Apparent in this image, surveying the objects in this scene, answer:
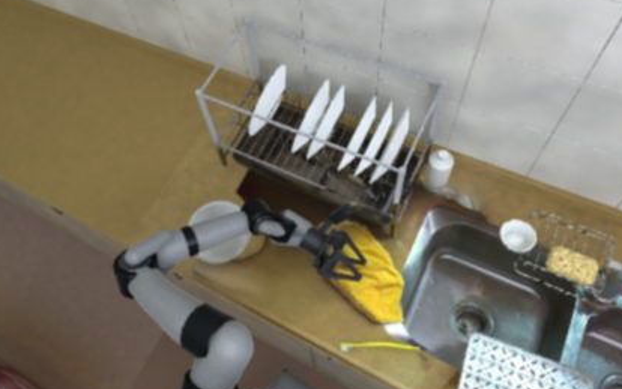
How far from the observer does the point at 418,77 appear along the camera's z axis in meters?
1.272

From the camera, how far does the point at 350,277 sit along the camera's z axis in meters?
1.226

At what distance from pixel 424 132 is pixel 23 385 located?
1644mm

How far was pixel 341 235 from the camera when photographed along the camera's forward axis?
129.9 cm

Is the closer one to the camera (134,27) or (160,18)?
(160,18)

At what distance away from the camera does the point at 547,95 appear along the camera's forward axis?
1202 mm

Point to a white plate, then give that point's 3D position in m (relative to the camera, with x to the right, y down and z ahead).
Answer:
[266, 102], at (-0.109, -0.224, 1.341)

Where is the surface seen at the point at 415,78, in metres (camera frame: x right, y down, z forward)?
(0.240, -0.274, 1.332)

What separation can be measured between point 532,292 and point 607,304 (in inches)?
8.31

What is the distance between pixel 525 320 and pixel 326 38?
90.5 centimetres

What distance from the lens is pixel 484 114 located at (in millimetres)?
1342

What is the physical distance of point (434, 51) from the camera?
1.224 metres

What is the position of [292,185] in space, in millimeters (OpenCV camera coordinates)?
(-55, -27, 1527)

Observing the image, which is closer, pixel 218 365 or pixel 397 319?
pixel 218 365

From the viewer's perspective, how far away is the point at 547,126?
1288 mm

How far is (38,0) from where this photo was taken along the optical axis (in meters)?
1.833

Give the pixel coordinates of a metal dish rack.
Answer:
(395, 209)

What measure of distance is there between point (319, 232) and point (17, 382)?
4.581ft

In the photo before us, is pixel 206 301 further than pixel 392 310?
Yes
